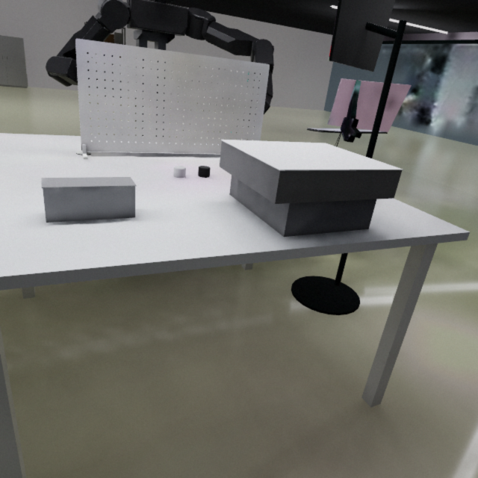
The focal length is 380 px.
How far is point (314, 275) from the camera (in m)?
2.280
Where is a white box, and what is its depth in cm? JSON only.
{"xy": [308, 179], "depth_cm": 81.5}
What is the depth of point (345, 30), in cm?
159.0
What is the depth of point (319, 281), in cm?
222.7
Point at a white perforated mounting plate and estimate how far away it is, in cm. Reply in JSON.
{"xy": [83, 63], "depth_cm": 125.9}
